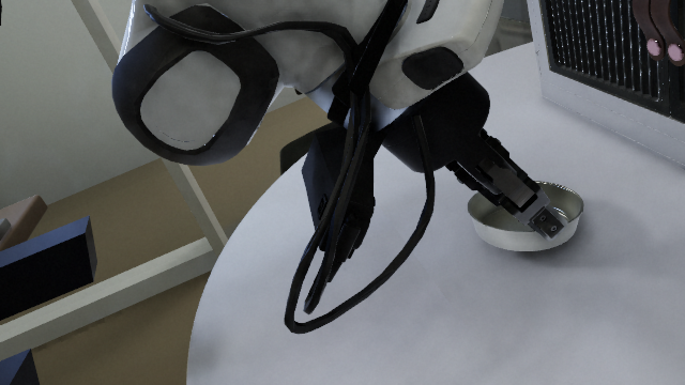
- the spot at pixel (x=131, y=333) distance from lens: 1842 mm
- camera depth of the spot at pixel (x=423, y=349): 392 mm
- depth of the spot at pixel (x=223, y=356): 462 mm
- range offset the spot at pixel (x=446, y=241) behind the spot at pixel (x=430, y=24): 217 mm
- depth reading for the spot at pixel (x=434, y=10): 283 mm
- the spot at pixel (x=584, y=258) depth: 416 mm
